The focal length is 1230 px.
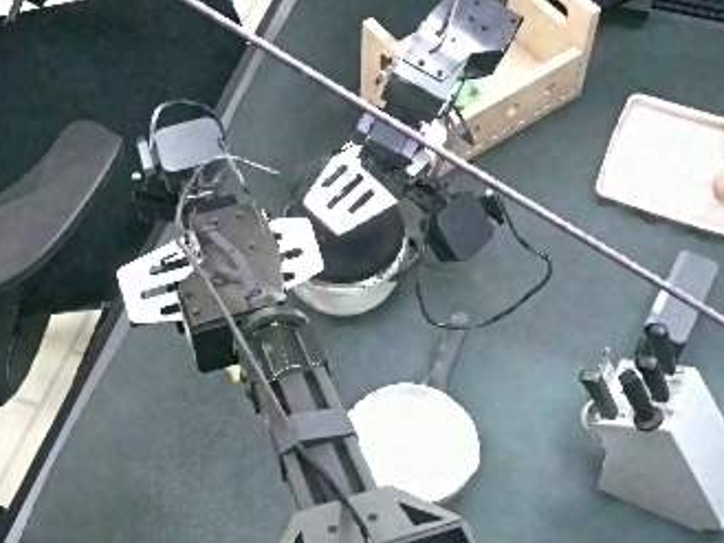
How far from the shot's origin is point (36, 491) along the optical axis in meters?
1.083

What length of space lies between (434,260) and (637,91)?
324 millimetres

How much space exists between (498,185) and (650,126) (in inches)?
47.50

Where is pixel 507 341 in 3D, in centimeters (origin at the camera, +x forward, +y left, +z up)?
(118.3, -13.7, -6.7)

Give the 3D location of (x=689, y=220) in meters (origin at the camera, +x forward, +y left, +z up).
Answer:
(1.255, -0.326, 0.050)

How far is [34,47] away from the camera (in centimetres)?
170.2

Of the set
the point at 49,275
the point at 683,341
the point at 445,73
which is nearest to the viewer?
the point at 445,73

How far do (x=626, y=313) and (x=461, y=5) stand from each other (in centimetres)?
38.9

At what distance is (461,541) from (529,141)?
2.609 ft

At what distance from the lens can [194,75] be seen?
1.674 m

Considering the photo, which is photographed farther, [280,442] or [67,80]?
[67,80]

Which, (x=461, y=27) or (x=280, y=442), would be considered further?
(x=461, y=27)

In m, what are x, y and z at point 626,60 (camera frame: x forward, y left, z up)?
(1.400, -0.293, 0.235)

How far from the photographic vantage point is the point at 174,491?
1.085m

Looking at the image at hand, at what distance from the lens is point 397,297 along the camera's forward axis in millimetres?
1210

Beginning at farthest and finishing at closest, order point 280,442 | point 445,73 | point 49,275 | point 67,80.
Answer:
point 67,80 → point 49,275 → point 445,73 → point 280,442

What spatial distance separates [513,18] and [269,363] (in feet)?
1.348

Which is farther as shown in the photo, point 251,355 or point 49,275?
point 49,275

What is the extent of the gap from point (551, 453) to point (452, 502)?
10.2cm

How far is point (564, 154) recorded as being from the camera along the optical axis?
1.319 m

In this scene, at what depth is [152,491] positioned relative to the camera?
108.5 cm

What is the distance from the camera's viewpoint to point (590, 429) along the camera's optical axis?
1050 millimetres

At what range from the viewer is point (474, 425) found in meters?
1.131
